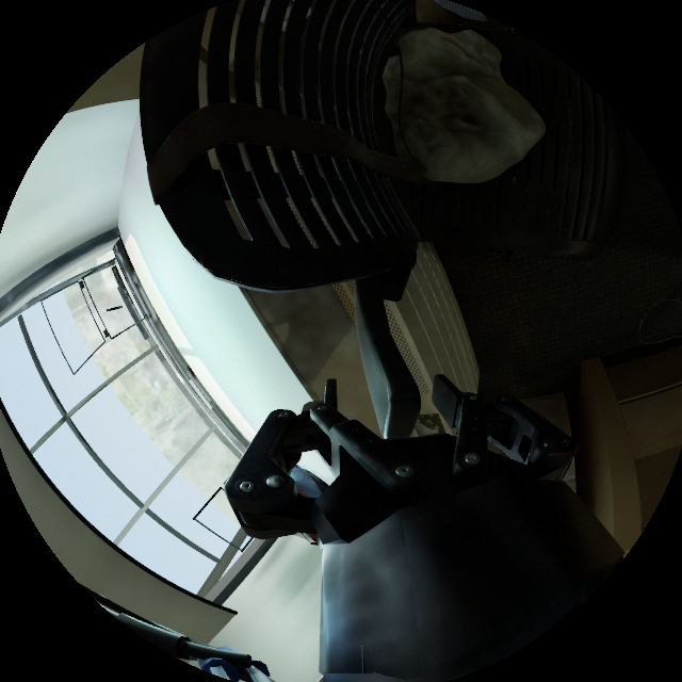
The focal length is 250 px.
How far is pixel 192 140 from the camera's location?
105 millimetres

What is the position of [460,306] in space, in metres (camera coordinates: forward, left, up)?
(0.898, -0.479, 0.138)

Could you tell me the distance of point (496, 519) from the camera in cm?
2.9

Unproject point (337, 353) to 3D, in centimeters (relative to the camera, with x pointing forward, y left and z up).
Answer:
(45.0, 0.7, -2.2)

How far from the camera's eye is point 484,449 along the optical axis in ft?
0.235

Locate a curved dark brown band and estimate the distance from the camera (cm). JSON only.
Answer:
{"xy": [275, 125], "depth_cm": 13.4}

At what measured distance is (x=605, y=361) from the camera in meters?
0.585

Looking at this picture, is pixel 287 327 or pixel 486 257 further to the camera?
pixel 486 257

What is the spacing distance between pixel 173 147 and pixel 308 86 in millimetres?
163

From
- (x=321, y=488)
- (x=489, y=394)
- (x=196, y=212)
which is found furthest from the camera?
(x=489, y=394)

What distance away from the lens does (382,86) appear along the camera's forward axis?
0.984 feet

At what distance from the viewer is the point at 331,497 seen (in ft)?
0.217

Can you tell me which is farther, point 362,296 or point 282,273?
point 362,296

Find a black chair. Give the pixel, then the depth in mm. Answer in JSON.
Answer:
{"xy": [210, 242], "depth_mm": 151}

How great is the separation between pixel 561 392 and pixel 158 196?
139.2cm

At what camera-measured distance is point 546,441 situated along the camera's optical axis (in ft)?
0.229

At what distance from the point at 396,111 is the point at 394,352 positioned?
415 millimetres

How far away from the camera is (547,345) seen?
0.764m

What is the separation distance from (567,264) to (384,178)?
788 mm
